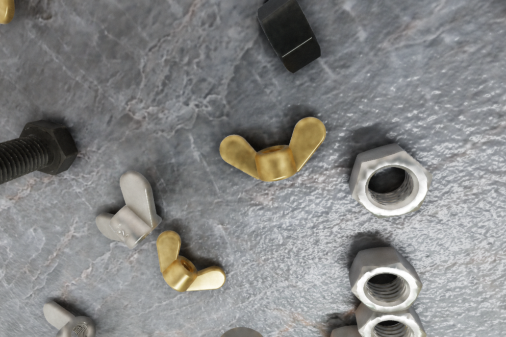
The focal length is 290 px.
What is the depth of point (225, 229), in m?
0.142
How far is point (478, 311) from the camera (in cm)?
12.6
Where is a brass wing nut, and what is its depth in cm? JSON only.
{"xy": [240, 153], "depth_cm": 11.4}
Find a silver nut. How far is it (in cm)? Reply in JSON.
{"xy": [420, 180], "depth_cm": 10.0}
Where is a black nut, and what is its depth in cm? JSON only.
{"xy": [281, 23], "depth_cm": 8.6}
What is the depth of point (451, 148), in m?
0.106
